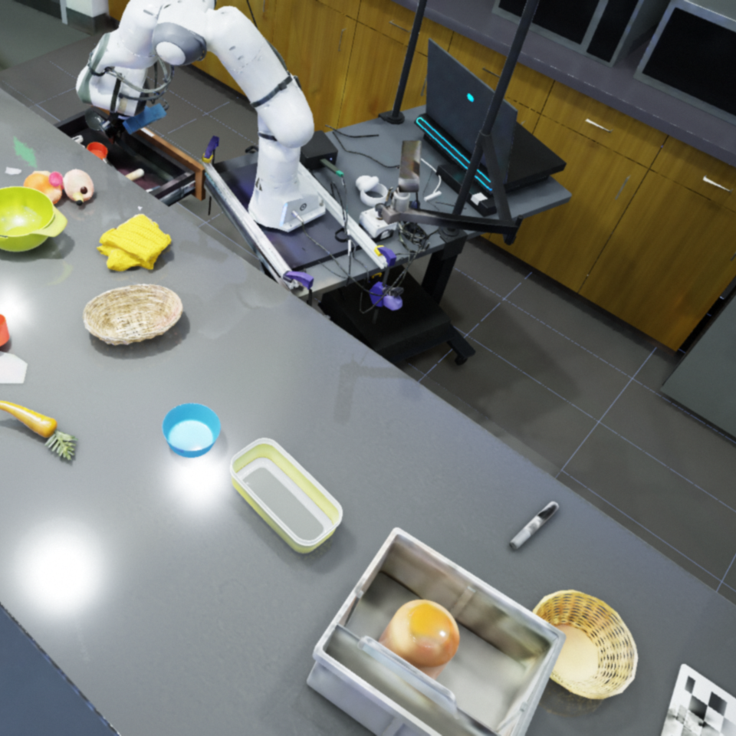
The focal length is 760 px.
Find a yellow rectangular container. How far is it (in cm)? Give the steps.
Location: (304, 510)
Edges: (240, 450), (327, 538)
Size in pixels = √((327 − 240)² + (538 − 450)²) = 124 px
Actual size ≈ 24.4 cm
Depth = focal length × actual size / size in pixels = 760 × 24.4 / 124 = 149.5 cm
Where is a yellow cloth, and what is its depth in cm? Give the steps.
Location: (128, 238)
Edges: (106, 263), (161, 231)
Size in pixels = √((161 − 106)² + (263 − 231)²) = 64 px
Actual size ≈ 15.7 cm
Depth = focal length × actual size / size in pixels = 760 × 15.7 / 64 = 186.4 cm
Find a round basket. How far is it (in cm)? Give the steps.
Location: (579, 674)
Edges: (574, 590), (602, 699)
Size in pixels = √((602 − 574)² + (699 − 590)²) = 113 px
Actual size ≈ 18.7 cm
Depth = focal length × actual size / size in pixels = 760 × 18.7 / 113 = 125.8 cm
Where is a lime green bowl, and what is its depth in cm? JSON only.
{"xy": [11, 210], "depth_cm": 194.2}
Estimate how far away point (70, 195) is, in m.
2.005
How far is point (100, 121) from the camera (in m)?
2.361
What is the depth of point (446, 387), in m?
2.945
